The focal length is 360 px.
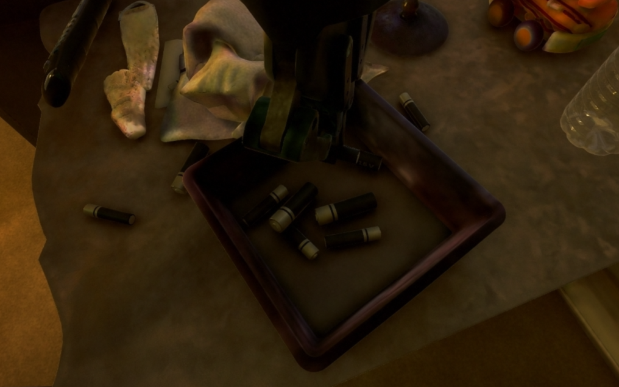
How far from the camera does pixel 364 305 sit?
0.257 metres

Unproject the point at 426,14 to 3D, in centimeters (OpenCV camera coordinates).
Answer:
(12.9, -19.7, 39.4)

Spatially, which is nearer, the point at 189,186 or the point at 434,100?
the point at 189,186

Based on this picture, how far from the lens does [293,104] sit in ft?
0.477

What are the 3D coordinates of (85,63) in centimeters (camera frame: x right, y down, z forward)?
(-25.4, -14.7, 40.4)

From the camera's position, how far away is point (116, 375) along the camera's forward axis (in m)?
0.254

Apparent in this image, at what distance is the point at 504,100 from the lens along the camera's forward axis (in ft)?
1.156

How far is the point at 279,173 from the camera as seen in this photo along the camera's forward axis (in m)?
0.317

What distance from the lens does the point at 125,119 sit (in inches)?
13.46

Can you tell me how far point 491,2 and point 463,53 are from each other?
0.221 feet

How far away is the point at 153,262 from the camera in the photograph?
292 millimetres

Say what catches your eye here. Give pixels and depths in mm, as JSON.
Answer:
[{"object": "small battery", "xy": [350, 156], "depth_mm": 241}, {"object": "black remote control", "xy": [60, 88], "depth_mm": 322}]

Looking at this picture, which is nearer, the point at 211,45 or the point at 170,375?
the point at 170,375

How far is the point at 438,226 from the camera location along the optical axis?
0.942 feet

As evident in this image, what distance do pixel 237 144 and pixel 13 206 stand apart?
104.4 centimetres

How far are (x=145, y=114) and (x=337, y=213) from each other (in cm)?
22.9

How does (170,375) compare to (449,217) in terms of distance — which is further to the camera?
(449,217)

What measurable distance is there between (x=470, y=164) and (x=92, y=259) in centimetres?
33.5
